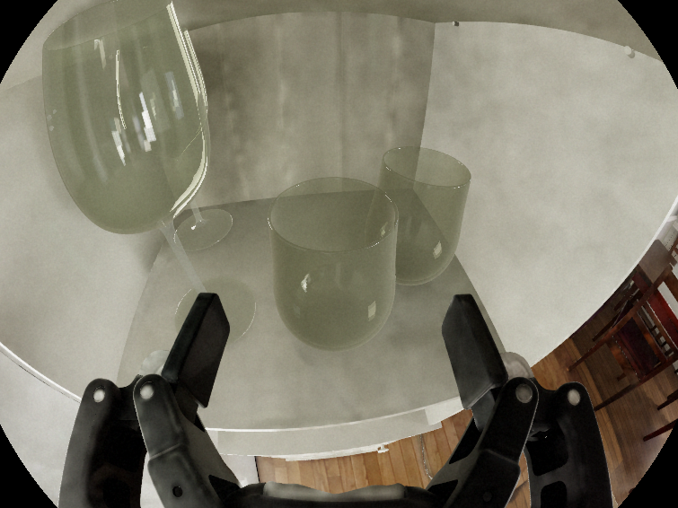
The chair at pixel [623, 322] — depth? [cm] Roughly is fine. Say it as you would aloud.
Seventy-four centimetres.
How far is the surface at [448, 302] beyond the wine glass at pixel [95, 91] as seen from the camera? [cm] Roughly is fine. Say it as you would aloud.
Seventeen centimetres.
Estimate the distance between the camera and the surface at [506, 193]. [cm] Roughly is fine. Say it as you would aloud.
Eighteen centimetres.
